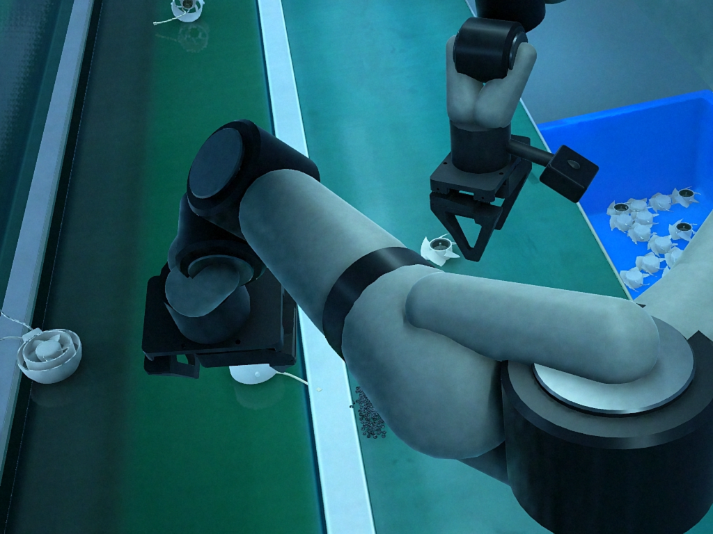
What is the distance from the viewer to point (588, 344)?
1.285 ft

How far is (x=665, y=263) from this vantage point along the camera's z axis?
5.032 feet

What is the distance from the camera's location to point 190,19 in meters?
1.748

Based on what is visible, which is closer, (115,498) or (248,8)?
(115,498)

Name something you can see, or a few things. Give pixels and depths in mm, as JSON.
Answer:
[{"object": "open fan", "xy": [35, 362], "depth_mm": 1031}, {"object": "fan blade", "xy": [651, 267], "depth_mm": 1510}]

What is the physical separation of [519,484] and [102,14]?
157.0 centimetres

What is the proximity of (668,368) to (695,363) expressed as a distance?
11 millimetres

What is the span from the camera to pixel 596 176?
1.610 meters

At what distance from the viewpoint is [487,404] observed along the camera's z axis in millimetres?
430

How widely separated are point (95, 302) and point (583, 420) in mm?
848

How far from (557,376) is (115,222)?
95.4 cm

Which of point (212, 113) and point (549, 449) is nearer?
point (549, 449)

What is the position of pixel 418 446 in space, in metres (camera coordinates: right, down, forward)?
(0.027, 0.077, 0.446)

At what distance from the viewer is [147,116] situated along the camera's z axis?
1490mm

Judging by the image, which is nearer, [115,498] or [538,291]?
[538,291]

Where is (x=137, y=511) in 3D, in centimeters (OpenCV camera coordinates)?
(-19.1, 21.4, 90.2)

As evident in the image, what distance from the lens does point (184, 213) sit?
26.09 inches

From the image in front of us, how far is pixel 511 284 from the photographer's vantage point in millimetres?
426
